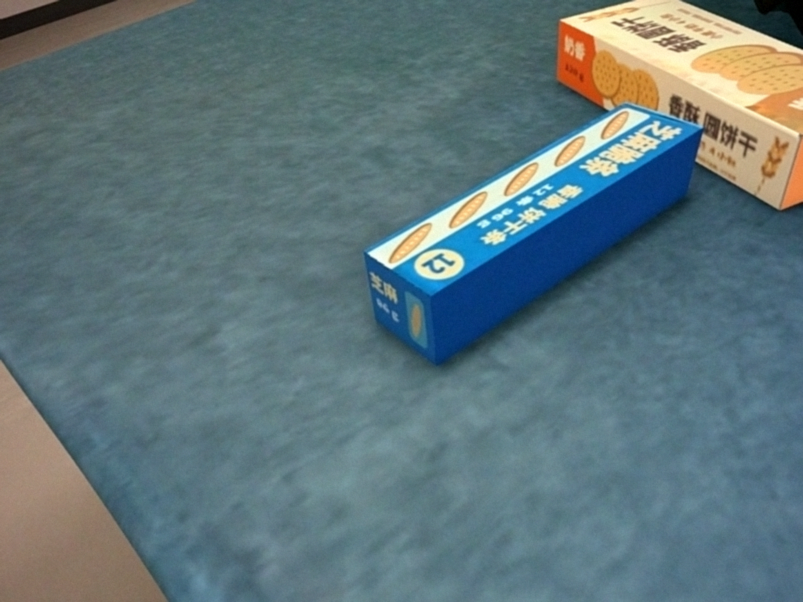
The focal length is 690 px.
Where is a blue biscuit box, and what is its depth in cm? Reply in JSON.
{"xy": [432, 301], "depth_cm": 31.1}
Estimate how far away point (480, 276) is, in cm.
32.6
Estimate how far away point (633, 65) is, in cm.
47.6
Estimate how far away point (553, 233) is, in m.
0.348
